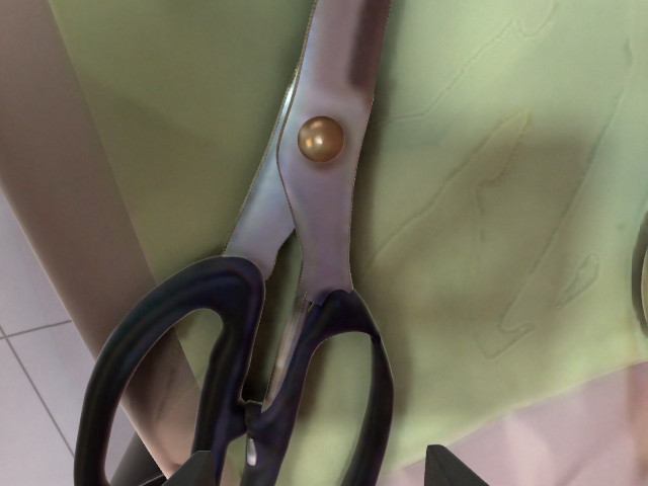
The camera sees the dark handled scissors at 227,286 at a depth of 5 inches.
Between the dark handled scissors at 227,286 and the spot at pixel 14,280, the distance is 25 inches.
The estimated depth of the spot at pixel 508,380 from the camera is 6 inches.
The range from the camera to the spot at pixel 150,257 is 5 inches.
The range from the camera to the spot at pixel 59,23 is 4 inches.
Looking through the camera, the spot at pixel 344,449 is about 6 inches away.
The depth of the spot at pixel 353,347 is 6 inches.
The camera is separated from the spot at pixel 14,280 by 26 inches.
